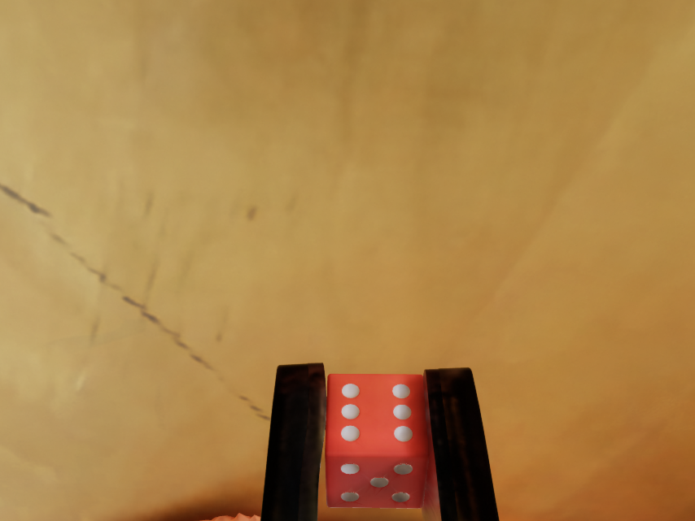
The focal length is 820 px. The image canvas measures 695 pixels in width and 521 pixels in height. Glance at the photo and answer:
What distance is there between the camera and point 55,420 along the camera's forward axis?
0.650 feet

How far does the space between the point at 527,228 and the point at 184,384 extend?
0.09m

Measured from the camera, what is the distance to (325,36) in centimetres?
12.9

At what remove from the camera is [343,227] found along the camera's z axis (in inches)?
6.20

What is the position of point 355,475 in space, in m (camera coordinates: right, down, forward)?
(0.001, 0.030, 0.114)

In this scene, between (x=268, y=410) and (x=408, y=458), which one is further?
(x=268, y=410)

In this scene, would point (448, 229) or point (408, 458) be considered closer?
point (408, 458)

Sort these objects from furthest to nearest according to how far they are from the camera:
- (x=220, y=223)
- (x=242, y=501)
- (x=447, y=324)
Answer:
(x=242, y=501)
(x=447, y=324)
(x=220, y=223)

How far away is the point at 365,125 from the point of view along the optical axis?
0.464ft

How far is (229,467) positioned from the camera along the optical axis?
0.21 m

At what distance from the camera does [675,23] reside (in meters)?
0.13

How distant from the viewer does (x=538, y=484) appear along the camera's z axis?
224mm

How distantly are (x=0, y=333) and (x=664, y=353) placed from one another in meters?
0.15

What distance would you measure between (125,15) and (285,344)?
81 mm

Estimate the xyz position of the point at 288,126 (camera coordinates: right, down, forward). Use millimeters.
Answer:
(-10, -23, 141)

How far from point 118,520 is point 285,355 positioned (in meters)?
0.09

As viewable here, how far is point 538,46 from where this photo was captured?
0.433ft

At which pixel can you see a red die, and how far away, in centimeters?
[384,439], 11.2 centimeters
